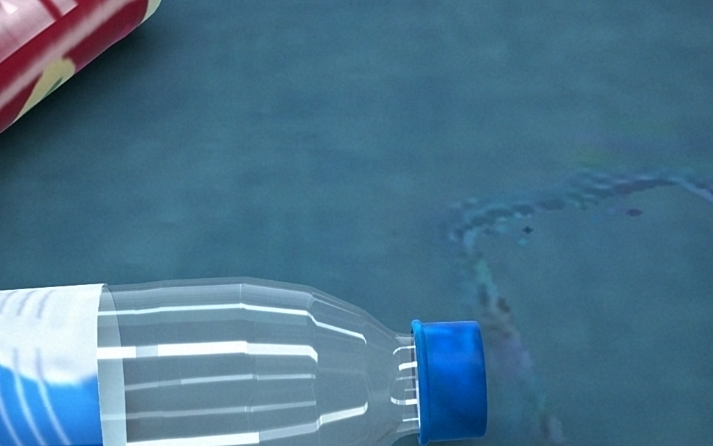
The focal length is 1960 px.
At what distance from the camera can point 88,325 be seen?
0.48 m

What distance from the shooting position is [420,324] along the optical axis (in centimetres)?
50.0

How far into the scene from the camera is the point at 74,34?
0.61 meters

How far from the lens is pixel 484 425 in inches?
19.51

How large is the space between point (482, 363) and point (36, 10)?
0.20 metres

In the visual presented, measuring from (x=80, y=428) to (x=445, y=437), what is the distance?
0.09m

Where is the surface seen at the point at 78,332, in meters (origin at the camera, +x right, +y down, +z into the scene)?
(-0.068, 0.027, 0.480)

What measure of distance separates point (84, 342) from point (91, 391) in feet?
0.04

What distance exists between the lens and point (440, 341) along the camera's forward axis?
1.623ft

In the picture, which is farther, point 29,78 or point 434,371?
point 29,78

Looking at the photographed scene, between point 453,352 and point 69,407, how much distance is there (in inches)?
3.80

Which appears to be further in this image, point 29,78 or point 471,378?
point 29,78

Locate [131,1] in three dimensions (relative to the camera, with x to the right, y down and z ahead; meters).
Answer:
(-0.072, -0.071, 0.630)

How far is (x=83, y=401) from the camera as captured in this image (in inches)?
18.66

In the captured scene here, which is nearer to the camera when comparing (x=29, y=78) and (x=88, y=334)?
(x=88, y=334)

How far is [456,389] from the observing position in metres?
0.49

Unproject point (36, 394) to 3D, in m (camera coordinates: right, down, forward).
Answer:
(-0.077, 0.041, 0.474)

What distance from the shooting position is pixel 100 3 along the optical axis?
2.026 ft

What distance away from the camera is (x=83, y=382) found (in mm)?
475

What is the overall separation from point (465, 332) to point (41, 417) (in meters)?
0.11

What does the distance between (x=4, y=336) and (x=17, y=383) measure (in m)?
0.01
